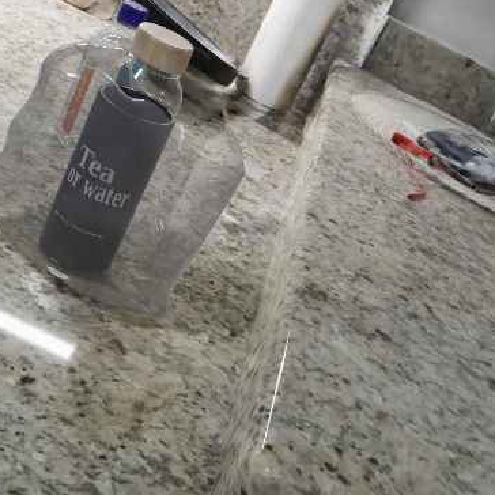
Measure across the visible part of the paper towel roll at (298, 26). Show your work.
Actual span ≈ 10.6 cm
Edges: (267, 10), (324, 39)
Span in pixels = √((324 − 267)² + (39 − 10)²) = 64 px
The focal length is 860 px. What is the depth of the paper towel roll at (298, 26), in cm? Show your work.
Depth = focal length × actual span ÷ span in pixels = 860 × 10.6 ÷ 64 = 142.4 cm
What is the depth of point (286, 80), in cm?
145.4
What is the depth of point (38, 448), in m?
0.589
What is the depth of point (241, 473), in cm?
50.5
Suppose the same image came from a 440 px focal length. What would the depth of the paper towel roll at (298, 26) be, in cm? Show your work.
Depth = focal length × actual span ÷ span in pixels = 440 × 10.6 ÷ 64 = 72.9 cm
